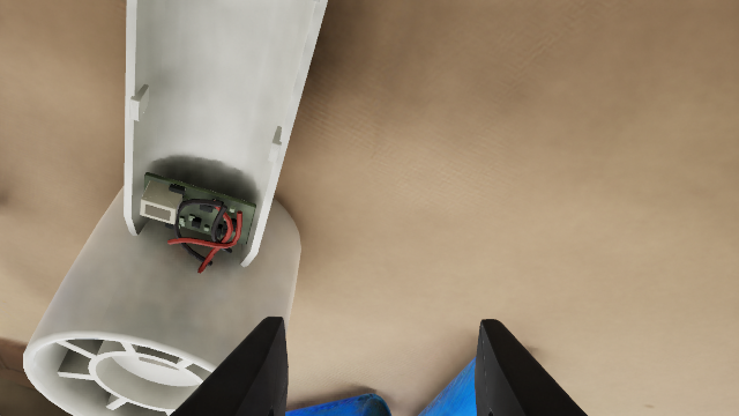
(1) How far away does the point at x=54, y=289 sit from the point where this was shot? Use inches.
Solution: 8.9 inches
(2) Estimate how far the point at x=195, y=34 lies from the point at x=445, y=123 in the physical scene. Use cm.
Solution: 5.7 centimeters
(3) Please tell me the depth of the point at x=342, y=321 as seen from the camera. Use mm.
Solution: 217 millimeters
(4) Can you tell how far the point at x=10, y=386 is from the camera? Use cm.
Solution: 29.4 centimeters
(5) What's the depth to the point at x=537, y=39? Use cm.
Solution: 13.0 centimeters
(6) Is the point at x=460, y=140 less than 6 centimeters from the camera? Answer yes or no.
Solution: No
